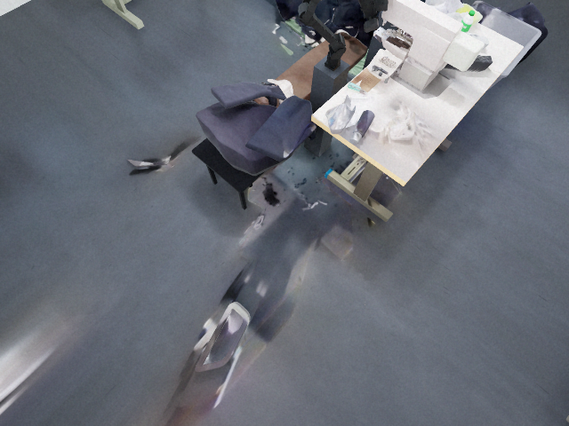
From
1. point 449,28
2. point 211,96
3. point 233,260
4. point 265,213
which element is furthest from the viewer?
point 211,96

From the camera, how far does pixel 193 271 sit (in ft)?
6.649

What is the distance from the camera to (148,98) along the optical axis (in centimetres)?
257.2

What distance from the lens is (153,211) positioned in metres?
2.183

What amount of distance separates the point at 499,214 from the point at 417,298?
878 mm

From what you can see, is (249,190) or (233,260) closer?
(233,260)

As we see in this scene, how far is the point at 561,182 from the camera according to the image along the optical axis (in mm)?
2343

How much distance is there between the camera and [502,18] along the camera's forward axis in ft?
7.637

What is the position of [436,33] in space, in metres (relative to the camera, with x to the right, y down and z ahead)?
(0.684, -0.812, 1.455)

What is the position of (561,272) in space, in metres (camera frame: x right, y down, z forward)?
(1.779, 0.386, 2.072)

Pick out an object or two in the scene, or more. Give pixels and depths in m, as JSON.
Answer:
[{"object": "dark purple cylinder", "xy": [360, 132], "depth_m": 1.492}, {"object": "white sewing machine", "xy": [420, 20], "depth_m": 1.464}]

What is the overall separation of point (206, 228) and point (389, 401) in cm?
148.3

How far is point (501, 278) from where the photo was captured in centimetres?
205.0

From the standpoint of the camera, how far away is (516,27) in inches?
90.94

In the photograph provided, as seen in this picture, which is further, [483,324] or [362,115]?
[483,324]

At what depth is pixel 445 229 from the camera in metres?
2.176

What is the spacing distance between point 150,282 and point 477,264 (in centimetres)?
207.9

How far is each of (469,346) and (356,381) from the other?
702 mm
